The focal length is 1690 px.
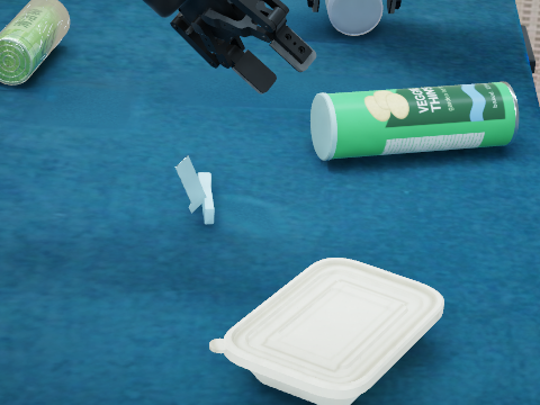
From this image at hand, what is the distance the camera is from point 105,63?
6.267 feet

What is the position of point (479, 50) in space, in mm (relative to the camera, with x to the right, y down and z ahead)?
(249, -181, 2009)

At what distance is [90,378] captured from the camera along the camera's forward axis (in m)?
1.34

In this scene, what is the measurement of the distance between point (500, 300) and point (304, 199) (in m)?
0.24

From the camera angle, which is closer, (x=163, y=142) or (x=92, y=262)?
(x=92, y=262)

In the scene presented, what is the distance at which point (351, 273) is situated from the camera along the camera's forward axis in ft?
4.67

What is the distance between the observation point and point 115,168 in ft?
5.50

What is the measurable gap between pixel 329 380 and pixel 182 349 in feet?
0.53

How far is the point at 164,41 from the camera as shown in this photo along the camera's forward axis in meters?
1.98

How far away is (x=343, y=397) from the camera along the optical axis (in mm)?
1269

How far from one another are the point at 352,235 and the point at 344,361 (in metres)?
0.29

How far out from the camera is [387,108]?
1.70m

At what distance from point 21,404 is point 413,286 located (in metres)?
0.34

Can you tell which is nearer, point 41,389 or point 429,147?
point 41,389

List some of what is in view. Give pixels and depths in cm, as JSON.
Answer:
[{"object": "light green cylinder", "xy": [16, 48], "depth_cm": 181.4}, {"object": "cream food container", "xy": [316, 334], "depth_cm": 133.8}]

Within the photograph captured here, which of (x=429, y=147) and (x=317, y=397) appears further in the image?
(x=429, y=147)

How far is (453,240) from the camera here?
1.58 metres

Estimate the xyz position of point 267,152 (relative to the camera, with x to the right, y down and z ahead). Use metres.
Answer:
(-0.003, -0.051, 1.727)
